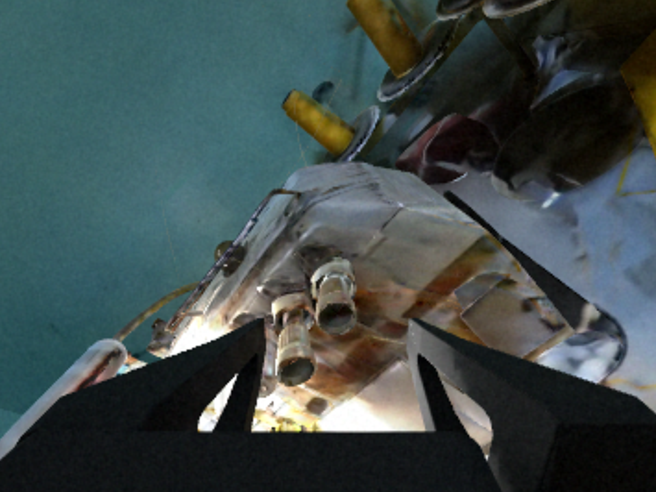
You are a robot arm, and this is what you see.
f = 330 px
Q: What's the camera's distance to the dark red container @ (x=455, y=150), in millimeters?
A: Roughly 402 mm
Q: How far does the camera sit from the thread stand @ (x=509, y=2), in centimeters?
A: Roughly 19.4 cm
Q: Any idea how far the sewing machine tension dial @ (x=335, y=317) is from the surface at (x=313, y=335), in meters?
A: Roughly 0.059 m
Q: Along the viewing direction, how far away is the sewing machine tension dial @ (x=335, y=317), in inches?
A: Roughly 5.7 in
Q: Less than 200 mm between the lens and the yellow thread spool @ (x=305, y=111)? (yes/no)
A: No
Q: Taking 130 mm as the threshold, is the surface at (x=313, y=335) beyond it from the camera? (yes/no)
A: Yes
